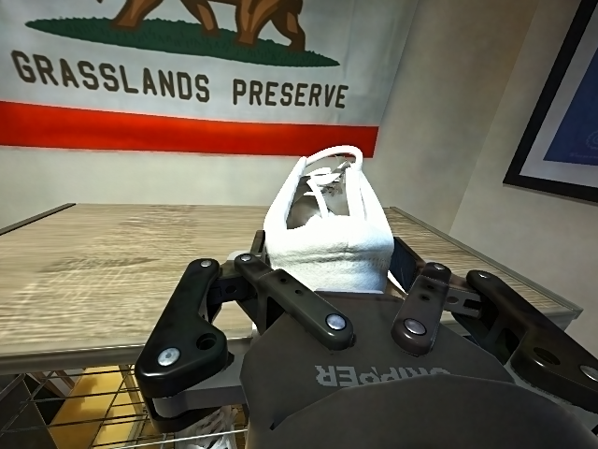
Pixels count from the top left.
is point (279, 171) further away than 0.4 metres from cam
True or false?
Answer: True
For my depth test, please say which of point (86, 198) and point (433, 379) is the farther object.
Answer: Point (86, 198)
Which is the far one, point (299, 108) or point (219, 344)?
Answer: Point (299, 108)
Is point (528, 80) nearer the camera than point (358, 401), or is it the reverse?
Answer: Point (358, 401)
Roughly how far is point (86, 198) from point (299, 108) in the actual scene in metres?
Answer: Roughly 0.874 metres
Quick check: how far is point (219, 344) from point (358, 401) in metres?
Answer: Roughly 0.045 metres
